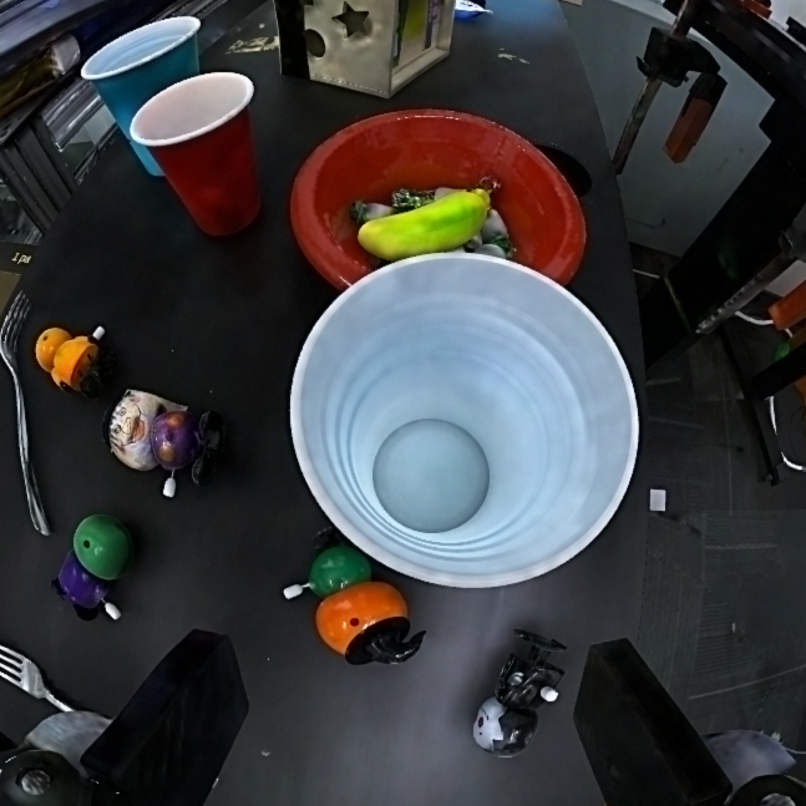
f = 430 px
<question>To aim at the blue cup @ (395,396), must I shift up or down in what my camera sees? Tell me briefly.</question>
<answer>Up, in its own frame.</answer>
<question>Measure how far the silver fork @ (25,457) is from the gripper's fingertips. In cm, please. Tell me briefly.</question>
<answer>Close to 26.9 cm.</answer>
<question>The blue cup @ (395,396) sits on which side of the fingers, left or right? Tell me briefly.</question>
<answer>Left.</answer>
